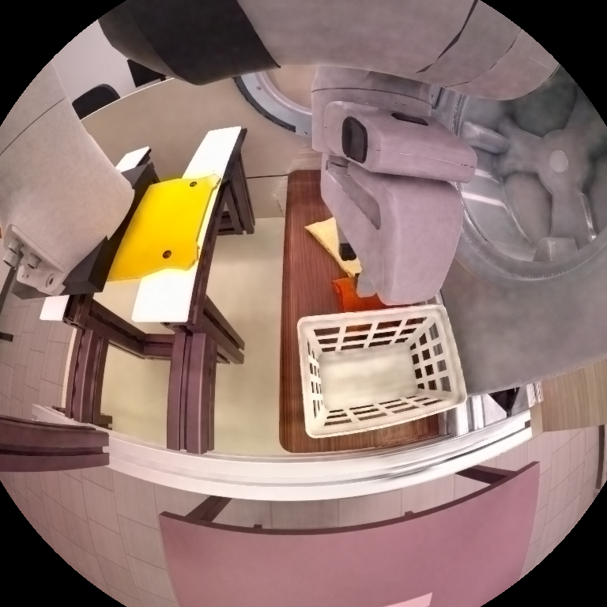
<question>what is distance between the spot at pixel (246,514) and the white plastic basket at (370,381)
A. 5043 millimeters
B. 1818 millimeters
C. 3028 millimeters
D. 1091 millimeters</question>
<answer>D. 1091 millimeters</answer>
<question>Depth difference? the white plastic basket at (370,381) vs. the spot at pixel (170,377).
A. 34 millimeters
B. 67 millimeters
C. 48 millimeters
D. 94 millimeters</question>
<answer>A. 34 millimeters</answer>
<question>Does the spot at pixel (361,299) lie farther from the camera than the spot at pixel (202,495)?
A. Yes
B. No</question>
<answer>B. No</answer>
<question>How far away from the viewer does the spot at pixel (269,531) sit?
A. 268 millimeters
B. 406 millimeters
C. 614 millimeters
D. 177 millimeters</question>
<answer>A. 268 millimeters</answer>
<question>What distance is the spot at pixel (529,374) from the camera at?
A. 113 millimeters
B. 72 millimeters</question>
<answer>A. 113 millimeters</answer>
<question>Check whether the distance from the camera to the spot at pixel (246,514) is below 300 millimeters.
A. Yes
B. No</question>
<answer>B. No</answer>
